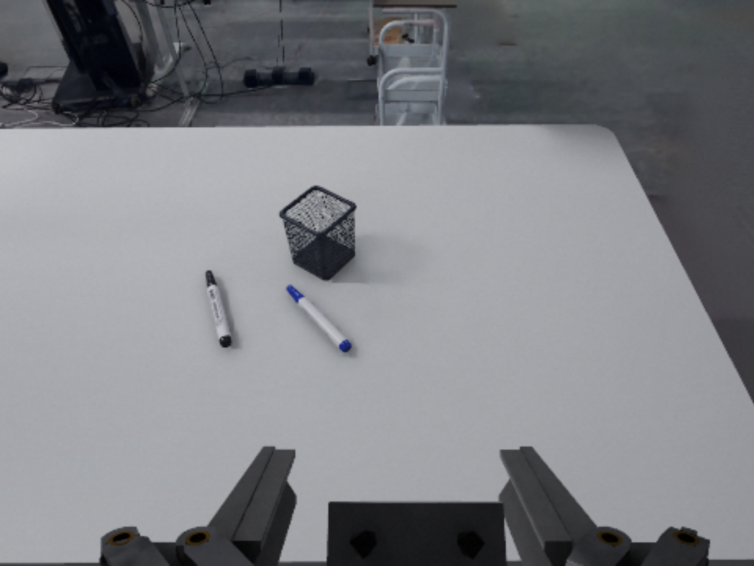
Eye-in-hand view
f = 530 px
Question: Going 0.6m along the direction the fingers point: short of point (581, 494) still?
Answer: No

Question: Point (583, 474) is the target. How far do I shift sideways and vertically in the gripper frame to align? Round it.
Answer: Right 0.21m, then down 0.18m

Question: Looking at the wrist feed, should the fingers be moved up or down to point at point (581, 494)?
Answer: Down

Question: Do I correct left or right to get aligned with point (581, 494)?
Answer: Right

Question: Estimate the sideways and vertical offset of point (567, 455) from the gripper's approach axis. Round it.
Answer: Right 0.19m, then down 0.17m

